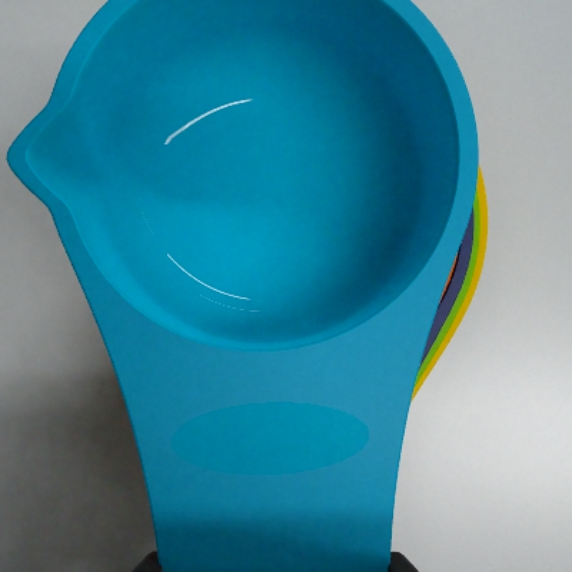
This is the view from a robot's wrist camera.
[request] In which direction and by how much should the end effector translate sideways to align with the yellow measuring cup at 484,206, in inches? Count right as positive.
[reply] 1.7
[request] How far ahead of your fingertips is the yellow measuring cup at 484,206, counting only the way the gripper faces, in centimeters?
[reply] 5.3
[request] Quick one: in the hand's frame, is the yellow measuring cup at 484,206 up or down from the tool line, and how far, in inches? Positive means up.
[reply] 1.9
